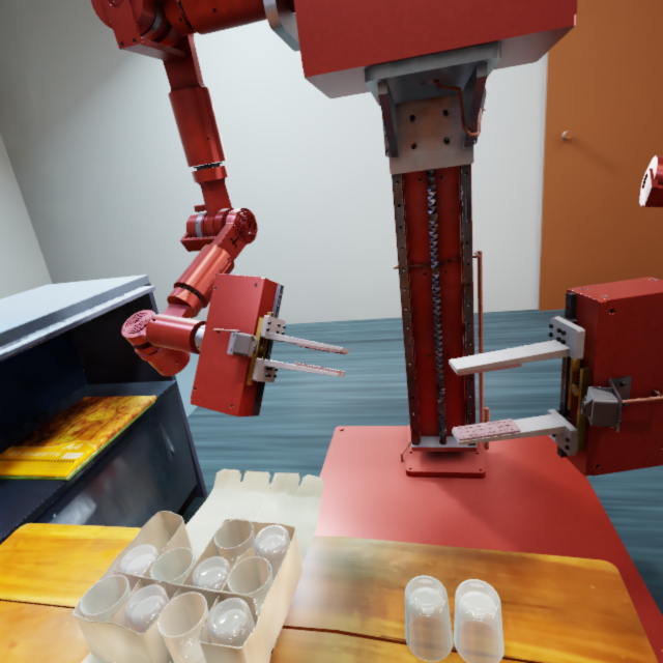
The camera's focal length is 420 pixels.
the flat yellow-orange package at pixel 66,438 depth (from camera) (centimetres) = 94.2
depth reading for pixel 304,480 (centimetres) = 68.8
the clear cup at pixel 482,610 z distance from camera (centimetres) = 40.3
